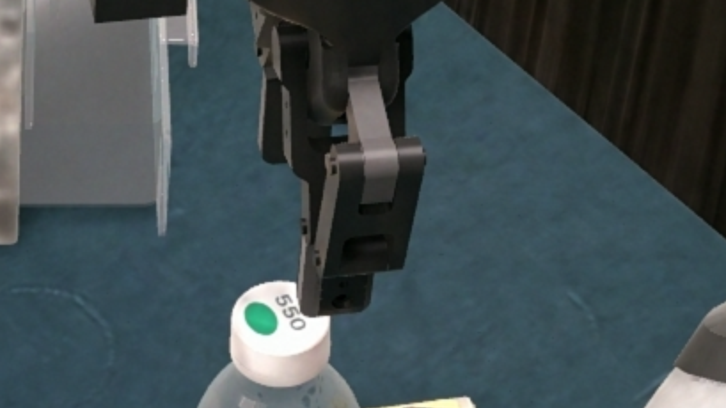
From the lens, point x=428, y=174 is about 1.42 m away.
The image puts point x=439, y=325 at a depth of 1.36 m.
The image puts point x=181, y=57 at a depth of 1.46 m.
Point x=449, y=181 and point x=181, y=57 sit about 0.14 m from each other.
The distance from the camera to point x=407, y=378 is 1.34 m.
